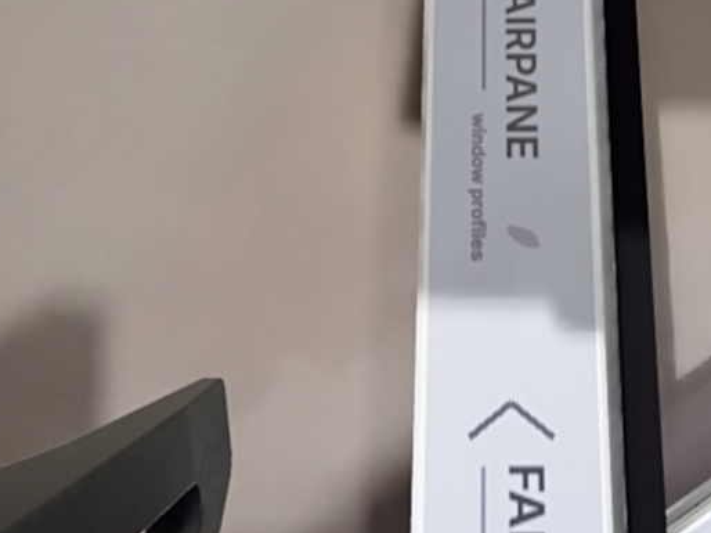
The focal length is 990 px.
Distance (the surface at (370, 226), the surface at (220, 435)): 121 millimetres
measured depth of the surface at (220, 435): 130 millimetres
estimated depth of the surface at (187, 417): 115 millimetres
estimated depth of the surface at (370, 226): 246 millimetres
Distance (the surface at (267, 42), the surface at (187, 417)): 163 millimetres
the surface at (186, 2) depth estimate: 264 millimetres
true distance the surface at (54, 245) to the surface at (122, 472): 166 millimetres
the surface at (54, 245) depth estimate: 253 millimetres
